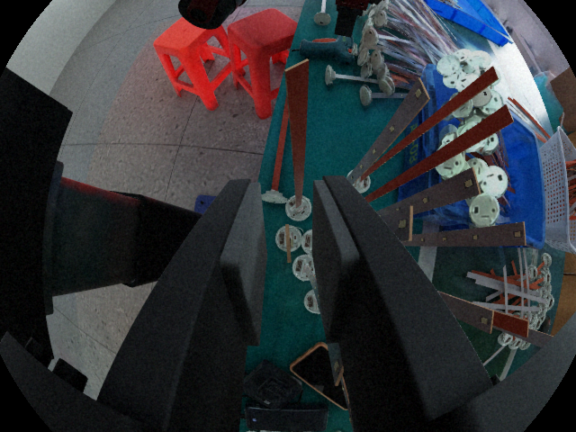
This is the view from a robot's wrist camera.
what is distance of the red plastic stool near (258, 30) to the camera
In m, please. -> about 0.707 meters
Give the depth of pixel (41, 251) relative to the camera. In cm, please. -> about 12.0 centimeters
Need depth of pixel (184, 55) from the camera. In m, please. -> about 0.750 meters
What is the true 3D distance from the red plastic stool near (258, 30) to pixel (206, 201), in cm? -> about 87.4 centimeters
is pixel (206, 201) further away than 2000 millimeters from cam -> no
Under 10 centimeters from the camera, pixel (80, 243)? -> no
